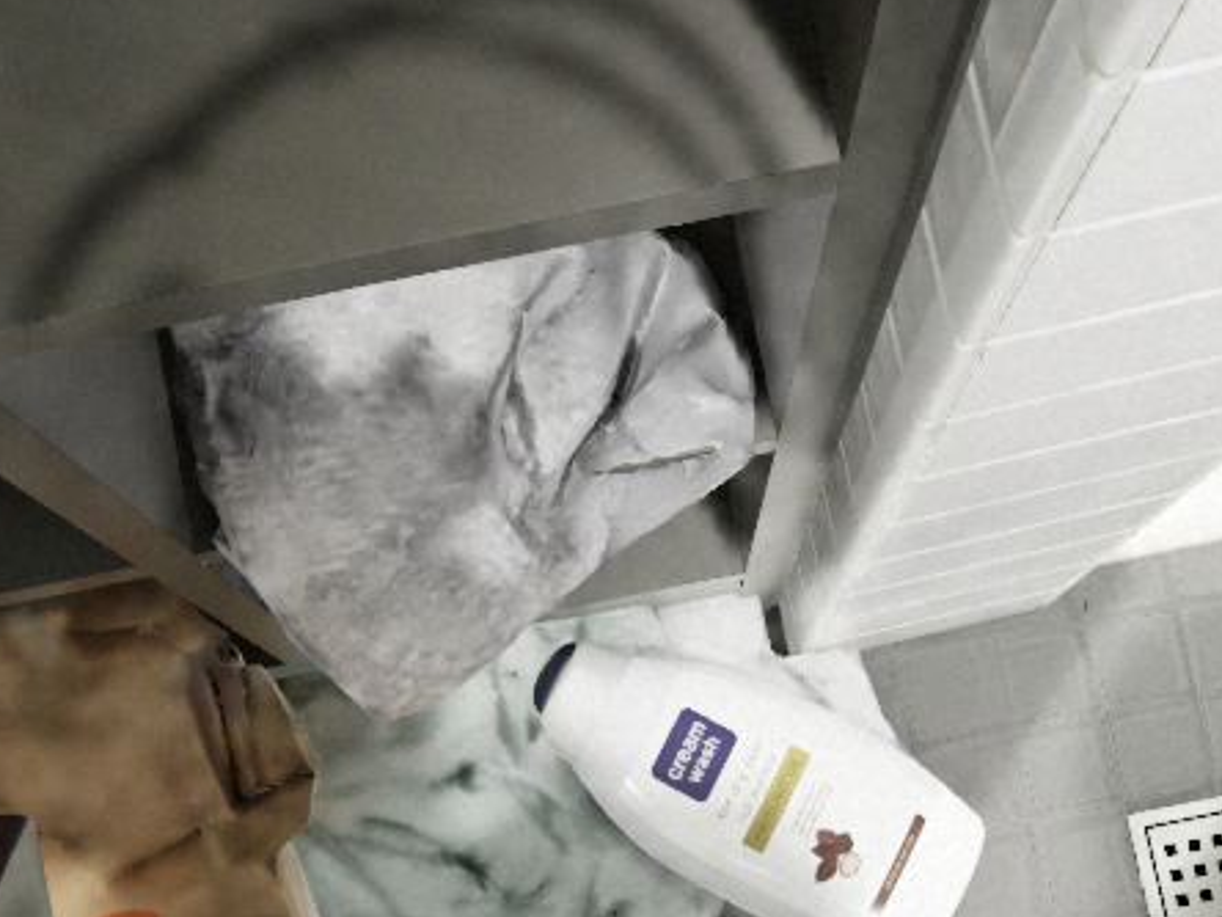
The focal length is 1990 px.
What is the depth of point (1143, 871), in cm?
103.2
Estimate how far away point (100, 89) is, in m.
0.415
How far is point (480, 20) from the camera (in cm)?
41.7
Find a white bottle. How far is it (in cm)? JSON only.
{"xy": [738, 783], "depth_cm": 95.0}
